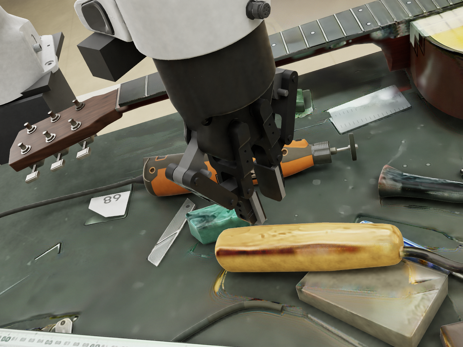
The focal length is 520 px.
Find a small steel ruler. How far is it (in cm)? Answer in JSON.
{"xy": [360, 110], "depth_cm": 62.7}
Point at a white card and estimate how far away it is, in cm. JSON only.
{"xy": [117, 203], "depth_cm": 61.8}
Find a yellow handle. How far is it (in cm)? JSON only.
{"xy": [340, 243], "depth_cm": 42.0}
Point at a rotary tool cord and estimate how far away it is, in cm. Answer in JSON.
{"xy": [31, 206], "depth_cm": 61.8}
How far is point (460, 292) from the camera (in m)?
0.429
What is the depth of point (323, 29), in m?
0.572
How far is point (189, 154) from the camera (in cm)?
34.8
